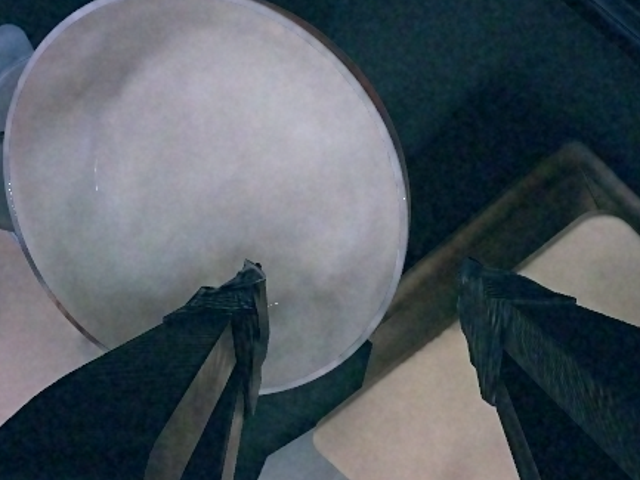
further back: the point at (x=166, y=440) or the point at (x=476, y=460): The point at (x=476, y=460)
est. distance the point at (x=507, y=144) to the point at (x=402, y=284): 3.5 in
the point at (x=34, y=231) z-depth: 7.8 in
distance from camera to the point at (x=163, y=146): 8.0 in
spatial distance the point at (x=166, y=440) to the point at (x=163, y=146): 5.5 in
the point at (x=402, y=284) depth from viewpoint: 13.7 in
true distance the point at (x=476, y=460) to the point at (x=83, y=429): 8.4 in
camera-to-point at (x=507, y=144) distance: 12.6 in
